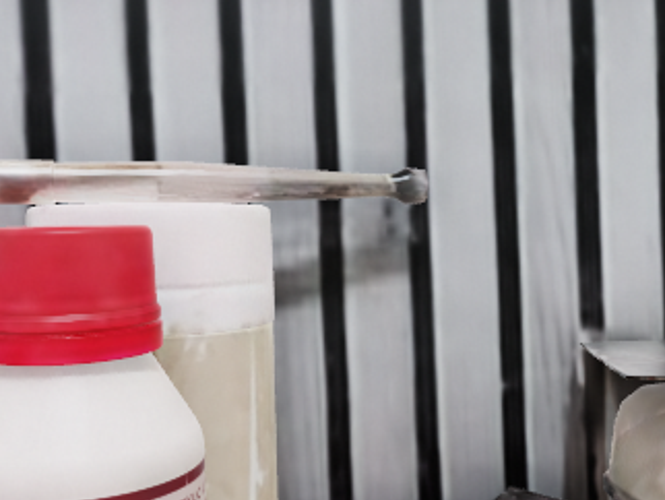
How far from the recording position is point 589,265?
0.805ft

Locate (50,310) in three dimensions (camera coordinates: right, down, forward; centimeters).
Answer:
(-4.5, 1.0, 12.8)

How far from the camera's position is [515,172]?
0.243 meters

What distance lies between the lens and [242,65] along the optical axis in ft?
0.763

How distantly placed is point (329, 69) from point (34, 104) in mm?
83

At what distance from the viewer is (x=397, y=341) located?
0.236m

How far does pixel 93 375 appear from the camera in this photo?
0.429 feet

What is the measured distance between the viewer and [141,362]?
0.139 m

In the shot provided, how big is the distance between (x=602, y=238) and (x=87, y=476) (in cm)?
17.7

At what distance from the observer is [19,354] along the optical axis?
12.7 cm

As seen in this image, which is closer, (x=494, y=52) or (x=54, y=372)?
(x=54, y=372)

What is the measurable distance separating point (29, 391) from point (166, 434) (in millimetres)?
23

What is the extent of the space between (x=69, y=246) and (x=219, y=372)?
5.7cm

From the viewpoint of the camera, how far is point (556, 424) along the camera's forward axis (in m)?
0.242

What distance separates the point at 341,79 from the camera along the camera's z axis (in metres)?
0.236

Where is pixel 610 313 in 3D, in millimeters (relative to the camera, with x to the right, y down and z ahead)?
(86, 20, 246)

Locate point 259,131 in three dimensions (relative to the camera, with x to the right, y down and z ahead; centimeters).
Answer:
(-2.1, -3.4, 23.3)

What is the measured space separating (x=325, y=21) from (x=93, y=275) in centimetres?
13.2

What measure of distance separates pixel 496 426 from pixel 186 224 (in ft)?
0.398
